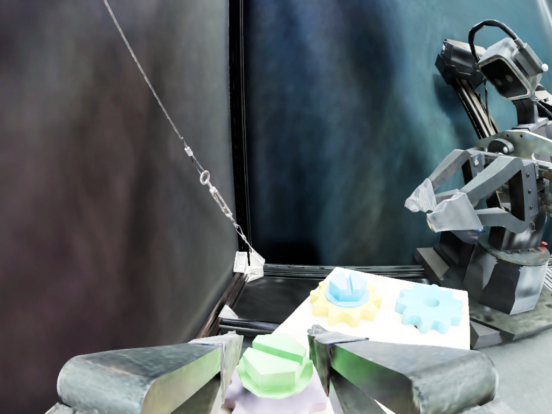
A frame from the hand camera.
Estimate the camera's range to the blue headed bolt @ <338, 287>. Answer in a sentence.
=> Its depth is about 171 millimeters.
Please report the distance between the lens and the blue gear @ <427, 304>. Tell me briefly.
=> 168 millimeters or so.
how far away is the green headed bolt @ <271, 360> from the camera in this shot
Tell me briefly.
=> Around 96 millimeters.
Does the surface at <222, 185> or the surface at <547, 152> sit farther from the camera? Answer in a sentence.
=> The surface at <222, 185>, it's more distant.
